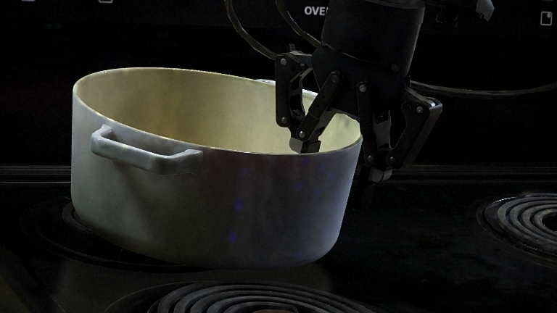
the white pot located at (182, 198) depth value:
5 ft
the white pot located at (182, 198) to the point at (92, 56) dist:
1 ft
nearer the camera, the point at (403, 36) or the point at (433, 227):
the point at (403, 36)
